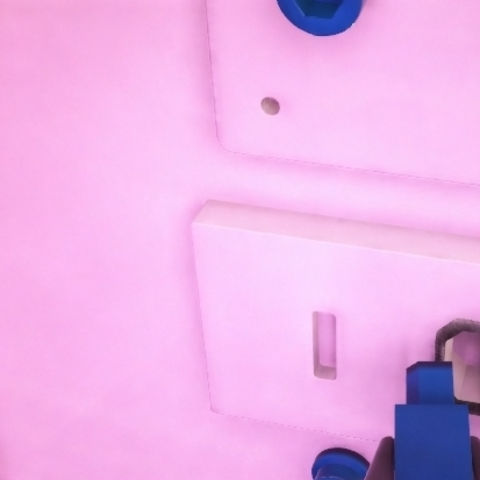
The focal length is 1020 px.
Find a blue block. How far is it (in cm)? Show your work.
Pixel: (435, 466)
Opposite edges: (395, 460), (471, 457)
Size in pixels = sqrt((471 - 395)**2 + (460 - 457)**2) = 76 px
True size ~ 1.2 cm
Distance from the camera = focal length * true size / size in pixels = 1020 * 1.2 / 76 = 16.1 cm
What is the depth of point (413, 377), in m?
0.17
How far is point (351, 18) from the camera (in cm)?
14.1
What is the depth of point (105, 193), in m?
0.20
